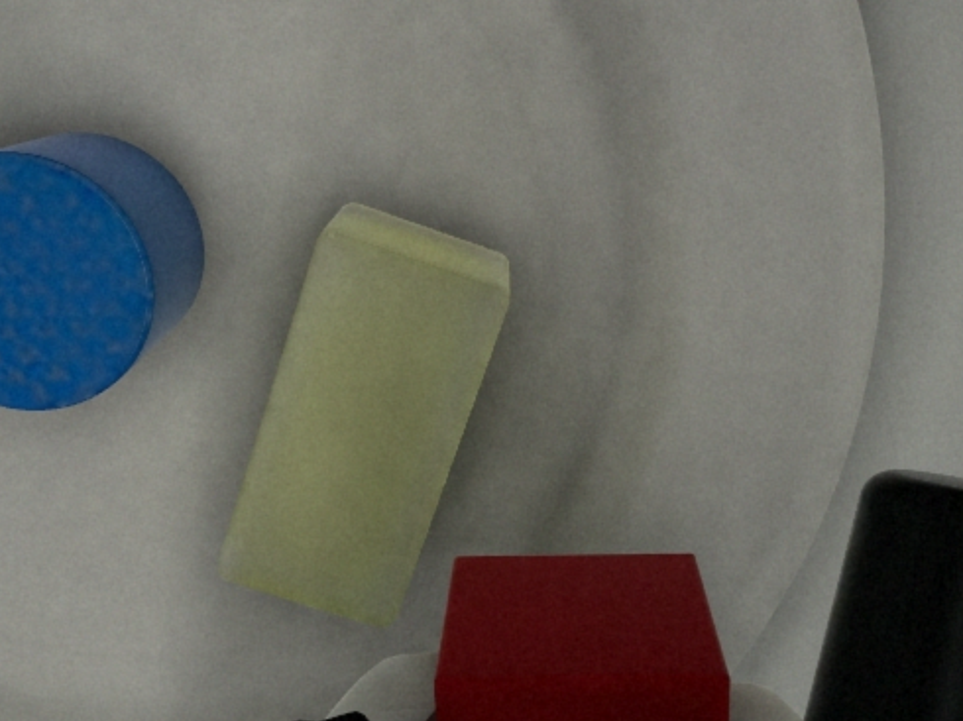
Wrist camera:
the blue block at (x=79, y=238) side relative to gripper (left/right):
Left
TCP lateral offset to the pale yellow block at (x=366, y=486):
Left: 17 millimetres
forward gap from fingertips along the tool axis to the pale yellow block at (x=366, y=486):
31 millimetres
